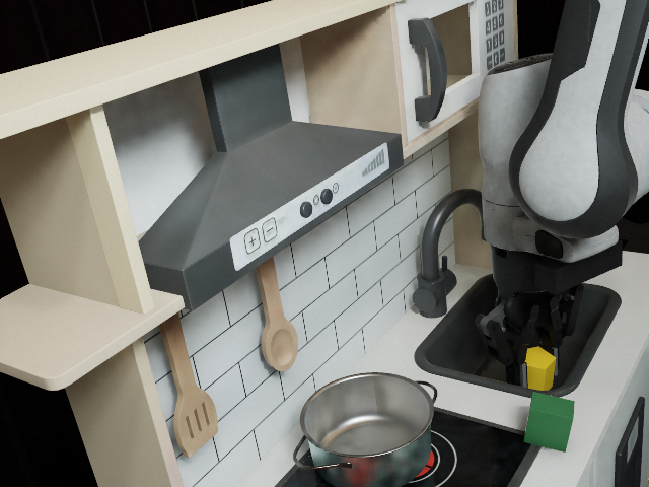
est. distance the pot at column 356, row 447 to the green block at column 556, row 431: 18 cm
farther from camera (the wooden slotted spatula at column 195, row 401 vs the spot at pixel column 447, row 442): The spot at pixel column 447, row 442
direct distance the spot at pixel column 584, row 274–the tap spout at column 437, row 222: 22 cm
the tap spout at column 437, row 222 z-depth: 86 cm
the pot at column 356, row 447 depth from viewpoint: 69 cm
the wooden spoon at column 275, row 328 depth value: 66 cm
